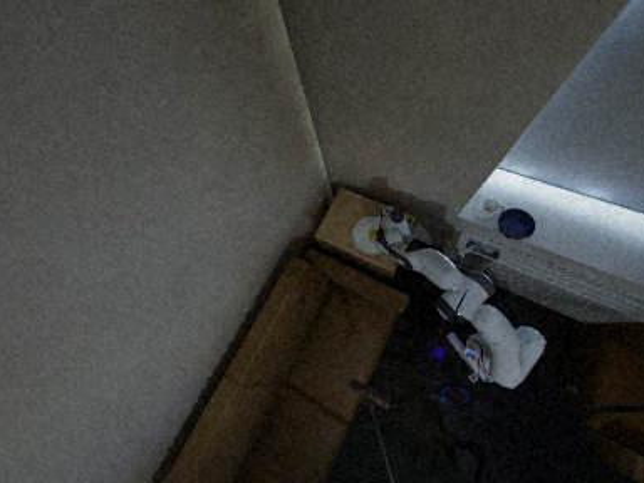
Seen from the camera, which is farther off, the dark blue bowl at column 514, row 218 or pixel column 351, row 188?
Pixel column 351, row 188.
I'd like to know the distance between the dark blue bowl at column 514, row 218 and pixel column 446, row 446.
5.5 ft.
How far into the scene is pixel column 259, row 285, counting from the camera?
5.5 ft.
distance camera pixel column 393, row 148
4.2 ft.
i need the depth for pixel column 599, row 280
4.6 ft.
